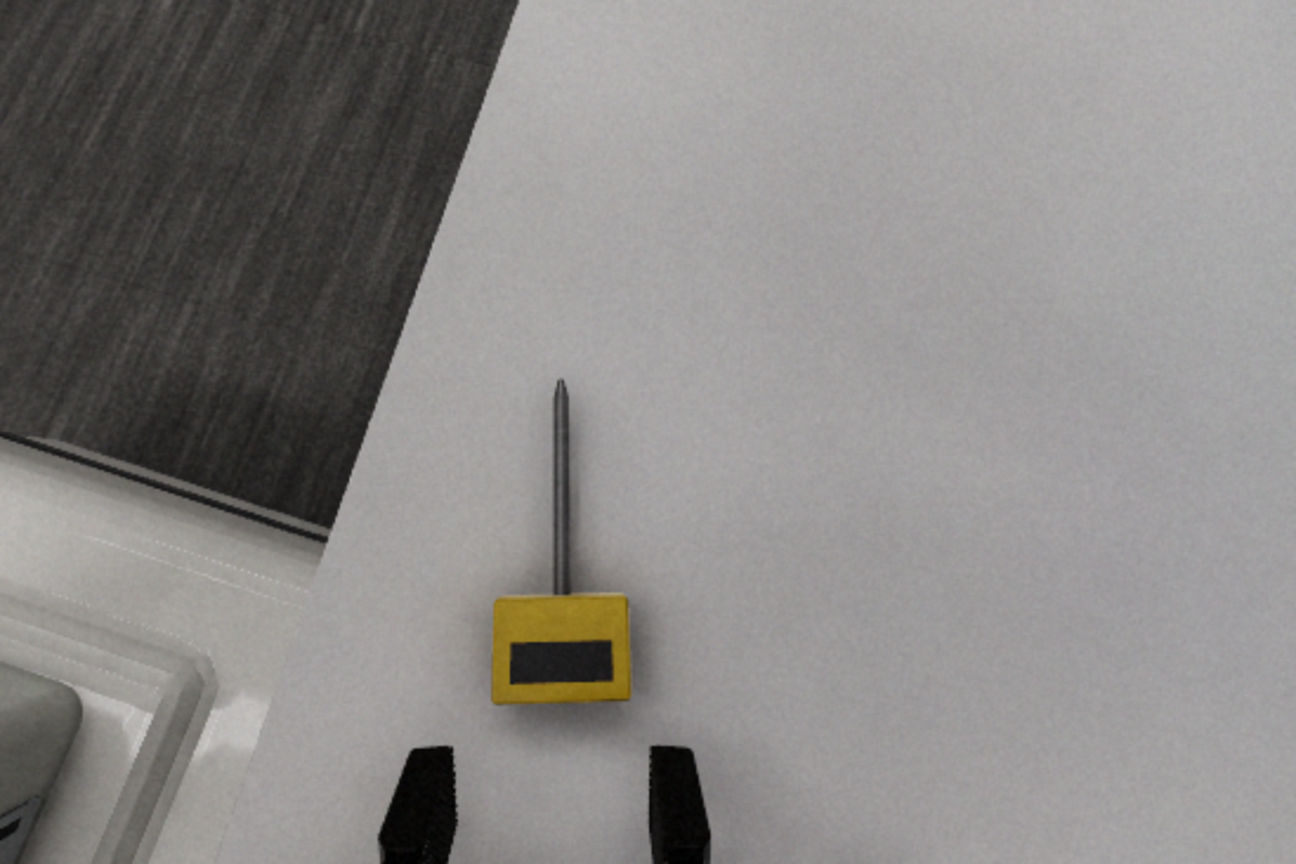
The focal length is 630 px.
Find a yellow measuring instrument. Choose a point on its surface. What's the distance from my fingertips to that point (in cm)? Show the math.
Where the fingertips would meet: pixel (552, 802), depth ≈ 11.7 cm
Yellow measuring instrument: pixel (574, 645), depth ≈ 13.6 cm
Ahead = object depth − fingertip depth = 13.6 − 11.7 = 1.9 cm
Right of the fingertips ≈ 0.4 cm
Down from the fingertips ≈ -2.0 cm
Total distance = √(ahead² + right² + down²) = √(1.9² + 0.4² + (-2.0)²) = 2.8 cm
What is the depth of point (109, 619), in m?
0.546
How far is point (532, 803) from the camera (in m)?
0.143
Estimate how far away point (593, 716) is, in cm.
14.7
